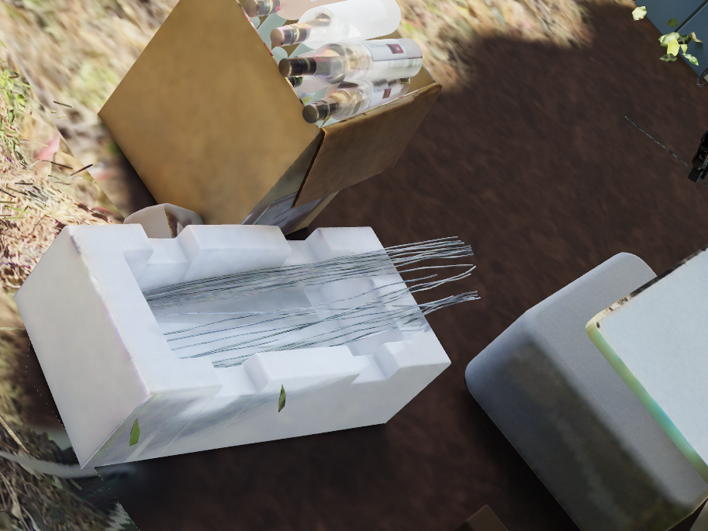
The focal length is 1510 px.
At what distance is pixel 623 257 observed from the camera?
3153 mm

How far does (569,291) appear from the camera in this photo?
9.698ft

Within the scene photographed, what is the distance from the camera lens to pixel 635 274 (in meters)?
3.137

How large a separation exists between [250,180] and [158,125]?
9.27 inches

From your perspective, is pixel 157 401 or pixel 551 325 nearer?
pixel 157 401

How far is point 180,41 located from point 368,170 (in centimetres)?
41.4

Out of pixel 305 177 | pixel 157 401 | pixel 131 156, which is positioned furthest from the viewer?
pixel 131 156

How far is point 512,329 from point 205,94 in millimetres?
722

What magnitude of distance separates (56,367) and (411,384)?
2.140 ft

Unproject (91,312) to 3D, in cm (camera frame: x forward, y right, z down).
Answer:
(230.0, -39.8, 7.1)

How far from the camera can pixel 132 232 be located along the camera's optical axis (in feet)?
7.930

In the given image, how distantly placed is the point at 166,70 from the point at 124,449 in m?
0.745

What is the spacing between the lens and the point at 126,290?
2322mm

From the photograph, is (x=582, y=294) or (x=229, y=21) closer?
(x=229, y=21)

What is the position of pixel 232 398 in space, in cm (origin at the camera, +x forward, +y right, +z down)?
(236.4, -19.0, 20.8)

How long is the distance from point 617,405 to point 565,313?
207 millimetres

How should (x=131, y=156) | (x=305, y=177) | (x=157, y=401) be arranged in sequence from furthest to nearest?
(x=131, y=156) > (x=305, y=177) > (x=157, y=401)

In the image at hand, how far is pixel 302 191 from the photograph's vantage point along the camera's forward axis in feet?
8.562

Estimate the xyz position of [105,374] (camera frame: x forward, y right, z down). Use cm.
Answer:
(227.9, -37.4, 16.3)

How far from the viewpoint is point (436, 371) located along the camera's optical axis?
2.690 m

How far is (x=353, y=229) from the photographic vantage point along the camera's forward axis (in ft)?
9.122

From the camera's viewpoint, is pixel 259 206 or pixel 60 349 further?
pixel 259 206

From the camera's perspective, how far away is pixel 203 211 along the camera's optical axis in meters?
2.742
